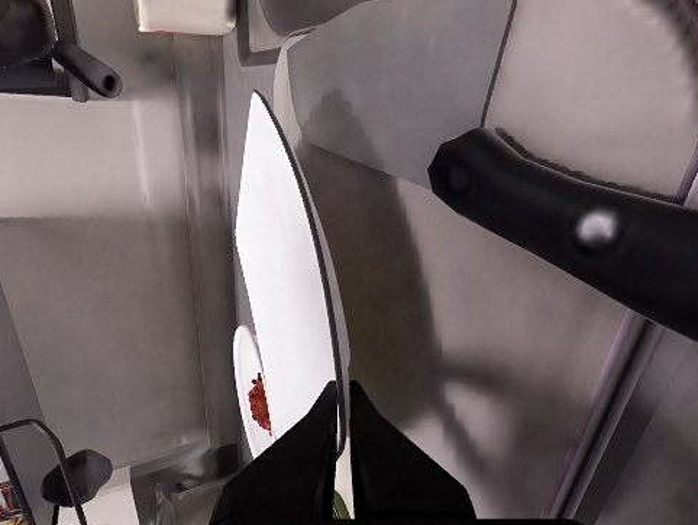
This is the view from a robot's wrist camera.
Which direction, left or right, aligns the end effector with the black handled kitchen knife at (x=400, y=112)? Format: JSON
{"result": "right"}
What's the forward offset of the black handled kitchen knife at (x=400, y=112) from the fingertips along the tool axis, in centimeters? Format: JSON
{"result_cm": 4.5}
